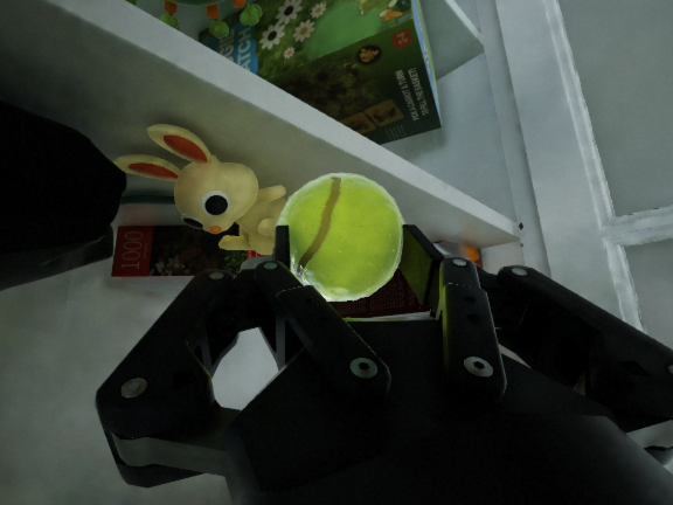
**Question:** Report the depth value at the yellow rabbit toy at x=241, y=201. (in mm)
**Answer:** 221 millimetres.

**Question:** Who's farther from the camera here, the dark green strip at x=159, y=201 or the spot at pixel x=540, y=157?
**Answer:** The spot at pixel x=540, y=157.

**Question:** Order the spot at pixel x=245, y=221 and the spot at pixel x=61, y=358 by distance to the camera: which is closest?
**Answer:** The spot at pixel x=245, y=221.

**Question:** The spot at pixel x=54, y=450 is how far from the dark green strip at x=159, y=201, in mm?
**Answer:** 344 millimetres.

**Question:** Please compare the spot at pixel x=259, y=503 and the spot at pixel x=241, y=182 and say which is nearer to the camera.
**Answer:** The spot at pixel x=259, y=503.

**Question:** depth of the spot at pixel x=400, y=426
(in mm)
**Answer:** 71 millimetres.

